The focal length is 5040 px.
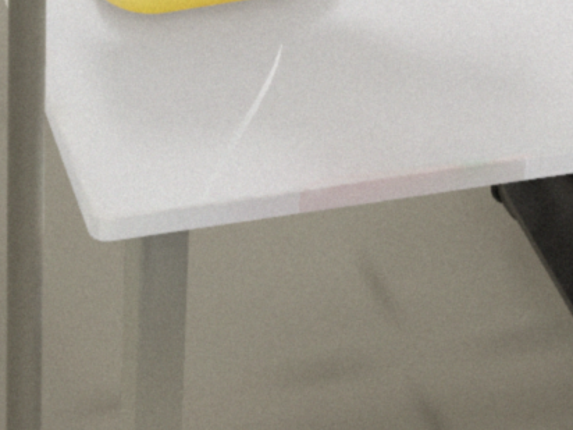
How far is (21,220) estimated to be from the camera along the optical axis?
3.254 m

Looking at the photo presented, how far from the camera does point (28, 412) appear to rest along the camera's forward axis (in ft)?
11.034

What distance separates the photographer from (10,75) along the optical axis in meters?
3.184

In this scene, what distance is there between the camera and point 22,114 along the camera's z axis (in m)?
3.197

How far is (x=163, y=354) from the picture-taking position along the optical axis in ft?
11.687

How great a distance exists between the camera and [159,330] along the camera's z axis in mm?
3546

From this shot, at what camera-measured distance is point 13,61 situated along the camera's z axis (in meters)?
3.173
